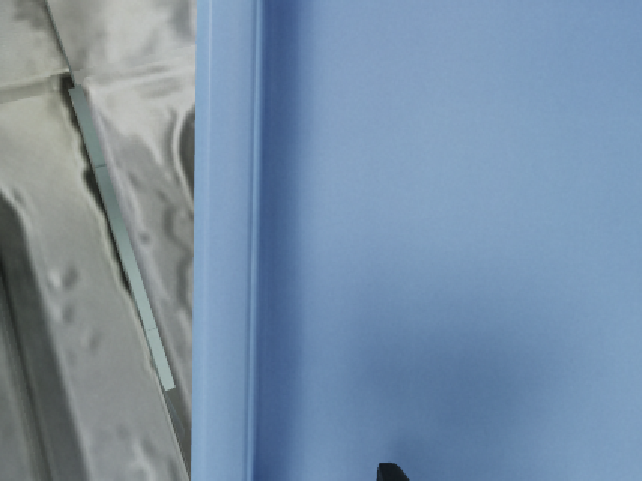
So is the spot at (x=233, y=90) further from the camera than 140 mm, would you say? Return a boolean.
false
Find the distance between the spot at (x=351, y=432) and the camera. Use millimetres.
126 mm
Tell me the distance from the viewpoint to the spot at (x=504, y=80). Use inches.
5.3 in
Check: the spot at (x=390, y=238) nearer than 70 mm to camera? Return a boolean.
false
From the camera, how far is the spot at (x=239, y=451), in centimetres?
8.4 cm
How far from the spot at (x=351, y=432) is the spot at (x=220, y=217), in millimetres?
64 mm
